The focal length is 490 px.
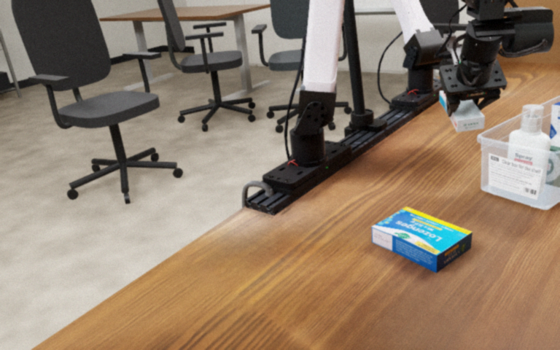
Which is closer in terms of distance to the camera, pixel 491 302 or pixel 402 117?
pixel 491 302

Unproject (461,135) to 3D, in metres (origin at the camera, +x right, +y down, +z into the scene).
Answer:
(0.389, -0.083, 1.047)

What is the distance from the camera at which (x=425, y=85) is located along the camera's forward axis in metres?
1.222

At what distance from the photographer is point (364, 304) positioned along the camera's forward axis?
58.4 centimetres

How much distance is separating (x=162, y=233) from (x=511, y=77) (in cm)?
159.7

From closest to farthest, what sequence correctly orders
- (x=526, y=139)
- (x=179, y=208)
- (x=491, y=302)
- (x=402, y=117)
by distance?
(x=491, y=302), (x=526, y=139), (x=402, y=117), (x=179, y=208)

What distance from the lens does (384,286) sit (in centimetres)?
61.1

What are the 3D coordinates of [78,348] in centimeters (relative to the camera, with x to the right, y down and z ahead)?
(-23.2, 19.9, 56.3)

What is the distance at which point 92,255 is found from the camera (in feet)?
7.128

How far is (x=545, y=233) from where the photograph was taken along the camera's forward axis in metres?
0.682

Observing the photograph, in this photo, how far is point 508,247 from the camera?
661mm

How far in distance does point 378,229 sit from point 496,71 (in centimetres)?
39.4

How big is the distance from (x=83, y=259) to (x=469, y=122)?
5.913 feet

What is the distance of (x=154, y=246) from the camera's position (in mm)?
2195

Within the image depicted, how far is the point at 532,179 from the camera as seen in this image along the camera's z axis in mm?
726

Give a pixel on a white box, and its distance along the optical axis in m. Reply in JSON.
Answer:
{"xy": [467, 119], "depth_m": 0.891}

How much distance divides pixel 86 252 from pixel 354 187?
1.695 metres

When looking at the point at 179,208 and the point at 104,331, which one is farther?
the point at 179,208
